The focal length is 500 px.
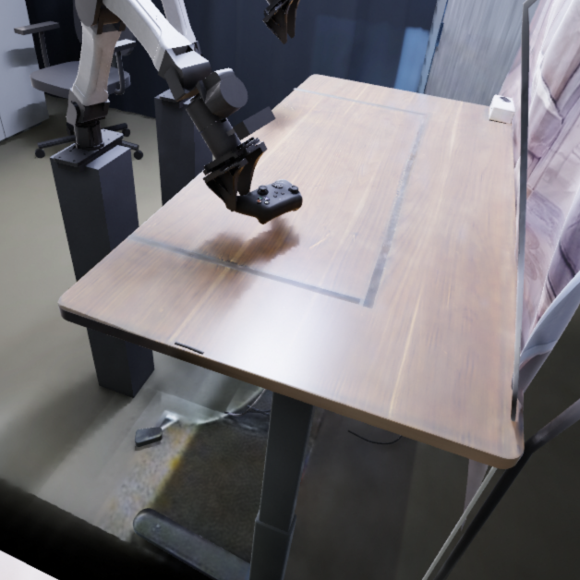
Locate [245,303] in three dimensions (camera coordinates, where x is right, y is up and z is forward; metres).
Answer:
(-0.077, -0.023, 0.859)

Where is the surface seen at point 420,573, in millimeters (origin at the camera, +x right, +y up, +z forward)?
(353, -766, 1398)

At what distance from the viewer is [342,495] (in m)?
1.54

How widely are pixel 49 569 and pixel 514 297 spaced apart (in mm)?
1310

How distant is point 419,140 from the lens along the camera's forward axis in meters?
1.49

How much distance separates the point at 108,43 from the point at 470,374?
93.4cm

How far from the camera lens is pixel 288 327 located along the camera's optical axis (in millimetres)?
824

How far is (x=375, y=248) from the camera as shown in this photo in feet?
3.36

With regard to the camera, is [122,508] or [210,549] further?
[122,508]

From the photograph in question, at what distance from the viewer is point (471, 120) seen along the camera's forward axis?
1659 millimetres

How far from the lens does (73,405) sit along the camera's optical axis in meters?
1.69

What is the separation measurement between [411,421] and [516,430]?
0.480ft

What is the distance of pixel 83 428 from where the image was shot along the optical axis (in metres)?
1.62

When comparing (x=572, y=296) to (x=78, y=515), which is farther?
(x=78, y=515)

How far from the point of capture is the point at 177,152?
5.501 feet

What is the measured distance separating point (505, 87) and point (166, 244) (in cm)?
152.6

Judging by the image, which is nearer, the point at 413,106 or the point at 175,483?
the point at 175,483

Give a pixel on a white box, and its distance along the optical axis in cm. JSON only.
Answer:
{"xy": [507, 109], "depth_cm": 163.5}

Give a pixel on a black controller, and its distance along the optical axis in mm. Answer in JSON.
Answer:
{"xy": [275, 197], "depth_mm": 970}
